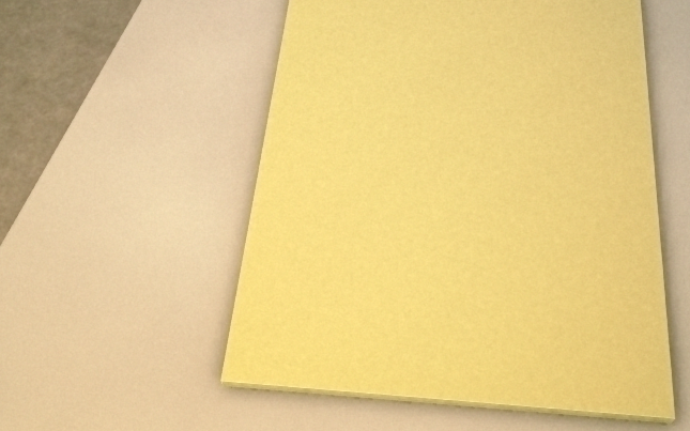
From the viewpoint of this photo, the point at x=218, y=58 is 55.8 cm away.
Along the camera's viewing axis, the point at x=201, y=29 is 57.1 cm out.
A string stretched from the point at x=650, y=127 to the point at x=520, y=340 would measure 14.7 cm.
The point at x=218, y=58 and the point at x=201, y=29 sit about 2.7 cm from each other.
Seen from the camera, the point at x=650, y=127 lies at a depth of 50.7 cm.
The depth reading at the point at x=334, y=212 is 49.0 cm.
